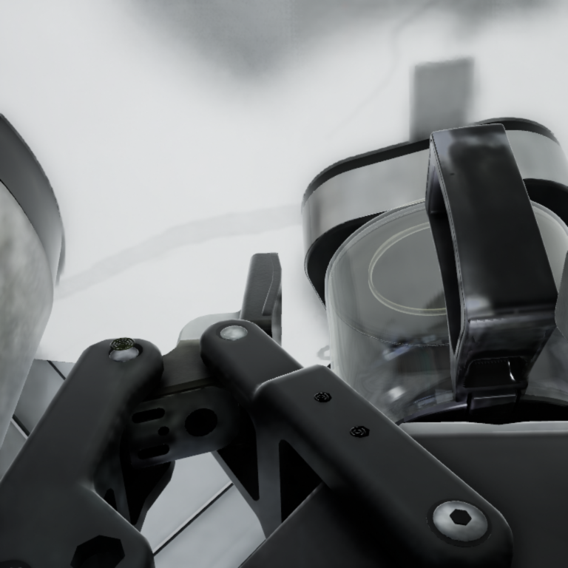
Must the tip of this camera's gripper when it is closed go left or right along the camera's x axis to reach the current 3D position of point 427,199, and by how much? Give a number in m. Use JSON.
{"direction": "right", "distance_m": 0.027}

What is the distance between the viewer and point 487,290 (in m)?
0.209

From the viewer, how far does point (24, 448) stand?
0.091m

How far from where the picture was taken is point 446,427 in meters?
0.099

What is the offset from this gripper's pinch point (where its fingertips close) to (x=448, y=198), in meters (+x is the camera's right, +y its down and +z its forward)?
(0.025, -0.027, 0.063)

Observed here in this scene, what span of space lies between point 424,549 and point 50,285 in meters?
0.322

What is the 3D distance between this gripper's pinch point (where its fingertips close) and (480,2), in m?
0.164

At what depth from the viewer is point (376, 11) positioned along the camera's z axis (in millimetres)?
278

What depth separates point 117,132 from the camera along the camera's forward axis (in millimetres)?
328

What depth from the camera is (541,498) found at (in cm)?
8.4

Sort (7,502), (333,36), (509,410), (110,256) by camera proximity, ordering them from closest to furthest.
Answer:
(7,502) → (509,410) → (333,36) → (110,256)

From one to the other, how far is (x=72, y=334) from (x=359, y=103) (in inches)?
10.98

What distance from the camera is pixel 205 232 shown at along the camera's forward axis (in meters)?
0.391

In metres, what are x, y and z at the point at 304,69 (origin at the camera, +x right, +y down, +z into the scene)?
(0.009, -0.098, 0.301)

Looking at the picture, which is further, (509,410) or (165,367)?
(509,410)

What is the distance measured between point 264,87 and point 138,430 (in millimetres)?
228

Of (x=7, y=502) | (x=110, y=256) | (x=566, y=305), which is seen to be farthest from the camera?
(x=110, y=256)

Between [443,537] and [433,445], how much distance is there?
2.4 cm

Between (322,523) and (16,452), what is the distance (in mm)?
436

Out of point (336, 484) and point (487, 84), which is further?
point (487, 84)

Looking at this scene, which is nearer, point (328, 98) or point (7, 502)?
point (7, 502)

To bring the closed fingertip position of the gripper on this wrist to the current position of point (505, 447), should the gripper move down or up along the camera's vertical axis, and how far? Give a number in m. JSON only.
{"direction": "down", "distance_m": 0.026}

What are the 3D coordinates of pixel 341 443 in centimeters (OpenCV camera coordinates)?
(0.7, 2.0, 8.4)

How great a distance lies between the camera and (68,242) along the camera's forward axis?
39.5 centimetres

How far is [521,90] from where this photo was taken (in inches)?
12.32

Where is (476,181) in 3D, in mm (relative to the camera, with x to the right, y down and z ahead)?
(69, -36, 234)

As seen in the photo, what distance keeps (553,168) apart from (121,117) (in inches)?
8.14
